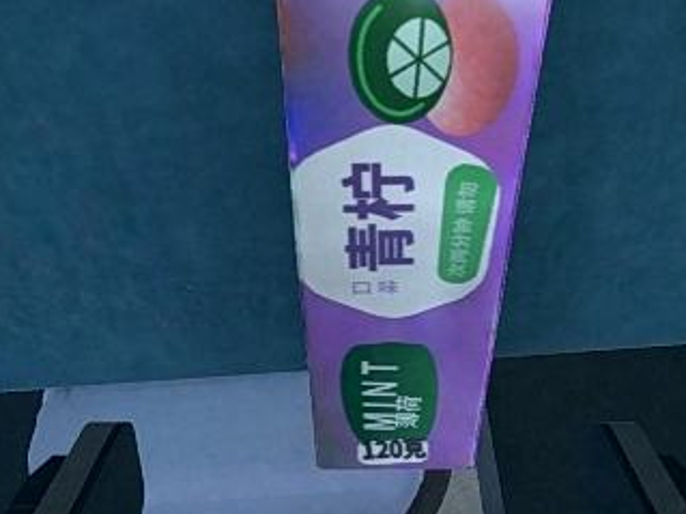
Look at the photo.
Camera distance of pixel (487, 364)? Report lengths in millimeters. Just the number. 183
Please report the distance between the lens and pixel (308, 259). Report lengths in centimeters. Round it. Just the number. 16
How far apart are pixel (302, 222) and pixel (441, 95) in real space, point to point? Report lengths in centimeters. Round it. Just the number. 5
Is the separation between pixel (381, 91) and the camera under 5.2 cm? No
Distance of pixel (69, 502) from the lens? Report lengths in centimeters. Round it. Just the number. 10
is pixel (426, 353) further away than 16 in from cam No
